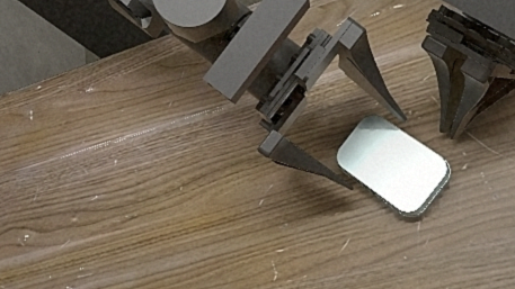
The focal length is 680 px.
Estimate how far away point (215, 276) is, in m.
0.672
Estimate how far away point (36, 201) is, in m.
0.789
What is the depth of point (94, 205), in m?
0.755
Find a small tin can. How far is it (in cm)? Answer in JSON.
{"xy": [365, 156], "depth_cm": 62.2}
